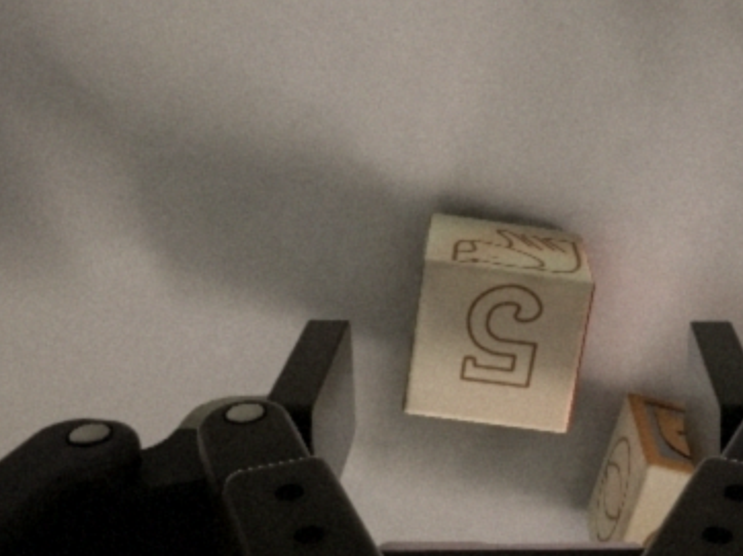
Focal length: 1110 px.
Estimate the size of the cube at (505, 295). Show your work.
Actual size ≈ 3.9 cm
Opposite edges: (487, 422), (515, 225)
Apparent size = √((515 − 487)² + (422 − 225)²) = 199 px
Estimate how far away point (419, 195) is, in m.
0.22
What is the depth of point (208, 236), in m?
0.22
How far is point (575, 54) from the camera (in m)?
0.21
